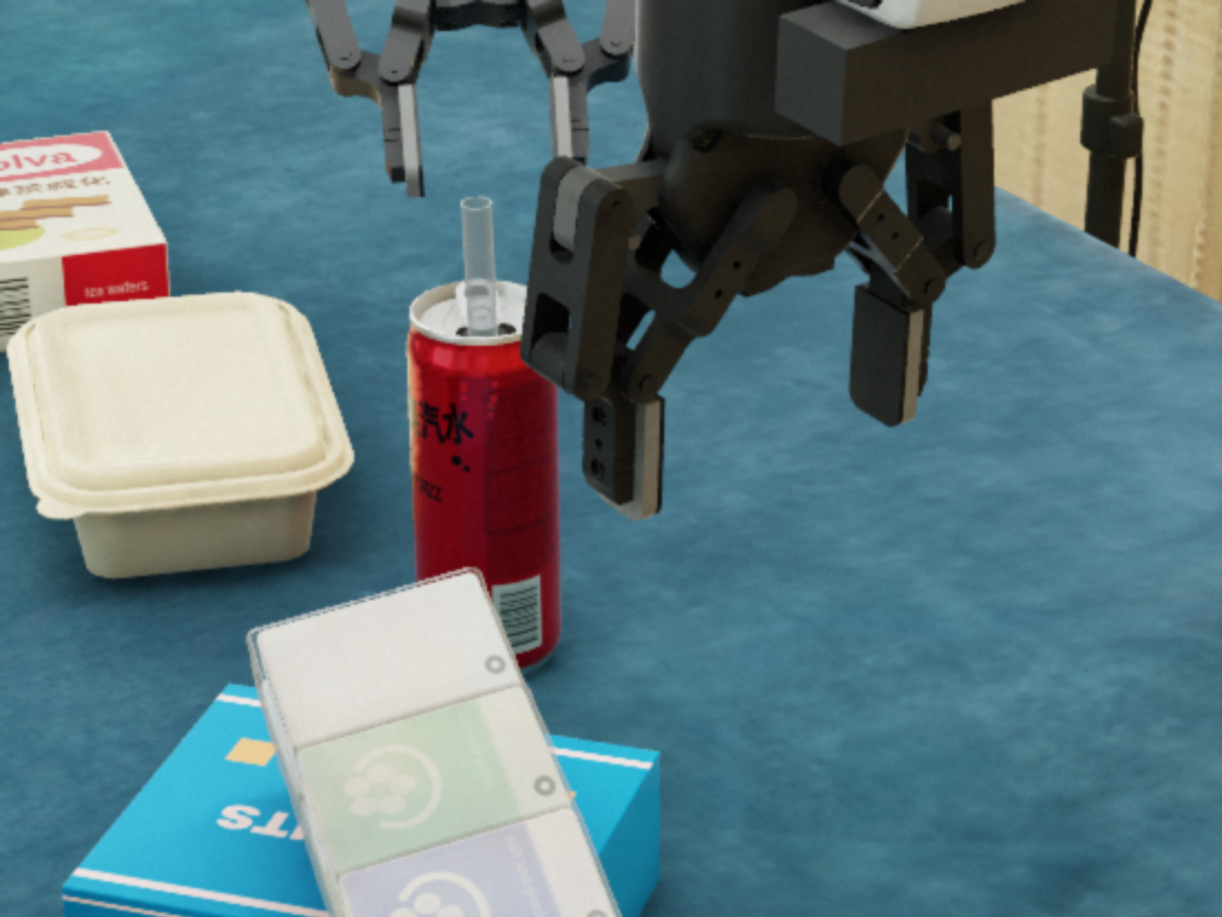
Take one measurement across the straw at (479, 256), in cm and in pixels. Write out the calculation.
True size: about 5.2 cm
Edges: (476, 197), (483, 336)
Size in the image = sqrt((483 - 476)^2 + (336 - 197)^2) = 139 px
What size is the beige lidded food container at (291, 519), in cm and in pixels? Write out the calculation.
True size: about 9.4 cm
Edges: (82, 548), (312, 524)
Size in the image = sqrt((312 - 82)^2 + (548 - 524)^2) = 231 px
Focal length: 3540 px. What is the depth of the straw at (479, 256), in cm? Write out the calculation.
Distance = focal length * true size / size in the image = 3540 * 5.2 / 139 = 132.4 cm
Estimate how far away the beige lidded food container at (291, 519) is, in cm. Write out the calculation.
Distance = focal length * true size / size in the image = 3540 * 9.4 / 231 = 144.1 cm
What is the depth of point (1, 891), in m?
1.246
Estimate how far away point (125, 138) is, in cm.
188.3
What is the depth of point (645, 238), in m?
0.946
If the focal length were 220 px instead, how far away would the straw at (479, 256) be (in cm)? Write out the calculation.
Distance = focal length * true size / size in the image = 220 * 5.2 / 139 = 8.2 cm
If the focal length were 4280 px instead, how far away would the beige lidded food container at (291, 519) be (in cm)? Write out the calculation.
Distance = focal length * true size / size in the image = 4280 * 9.4 / 231 = 174.2 cm
